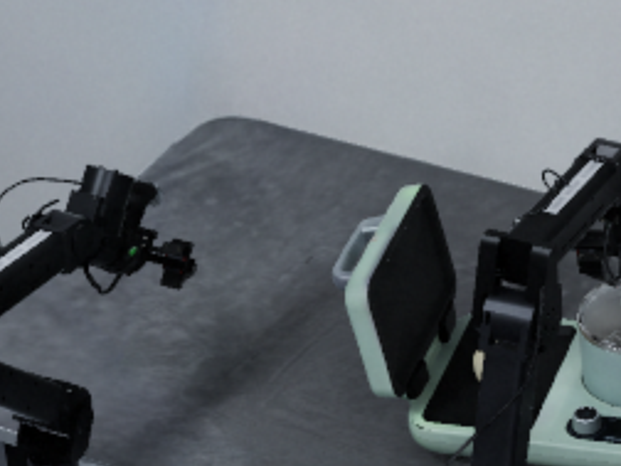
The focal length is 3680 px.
Tell me how far into the scene the spot at pixel column 102, row 55 sits, measured from the camera. Reply in plain English.

5.32 m from the camera.

Is the spot at pixel column 240, row 117 at less than 9.7 m from the camera? Yes or no?

yes

So how far is the spot at pixel column 102, row 55 from the spot at pixel column 240, row 117? Reply in plain English.

approx 0.25 m

how about the spot at pixel column 161, row 422, is it farther than 10 m from the camera
Yes or no?

no

Depth of the spot at pixel column 279, row 346 from the viewer? Reply in plain English.

Looks like 4.73 m.

In this picture, how far from the camera is the spot at pixel column 141, row 146? Reply in plain English.

Somewhere near 5.38 m.

I need to know: is the spot at pixel column 326, row 94 over 12 m from the camera? Yes or no?

no

